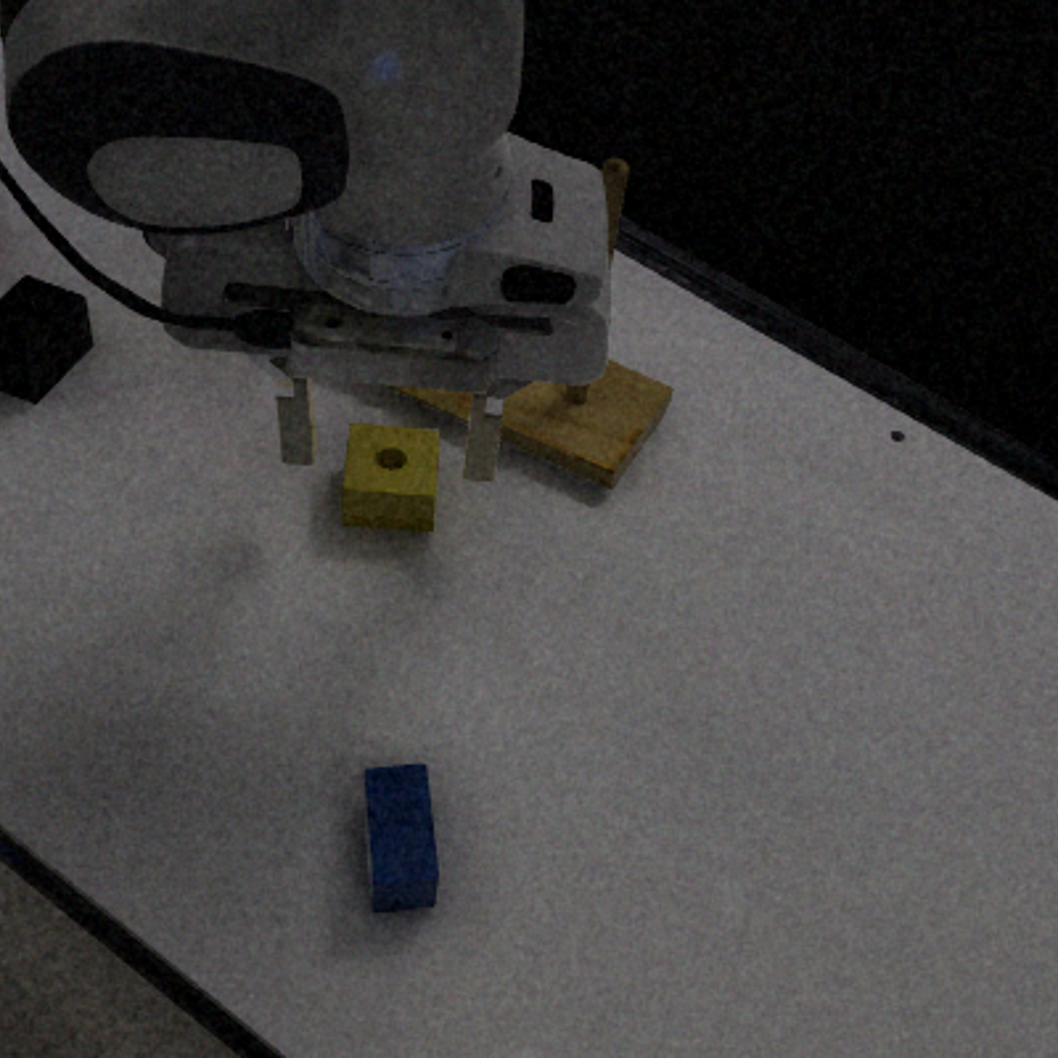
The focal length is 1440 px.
> What width must the gripper clear to close on the blue block at [408, 837]? I need it in centimetres.
3.0
> So how long's the blue block at [408, 837]? I need it in centimetres.
6.6
> How wide must the gripper open to fit around the yellow block at [403, 498]? I need it in centimetres.
4.9
> distance from camera to the blue block at [408, 837]? I need it in centimetres.
64.5
> Where along the depth axis is the yellow block at [403, 498], counting from the camera? I need it in centimetres.
77.9
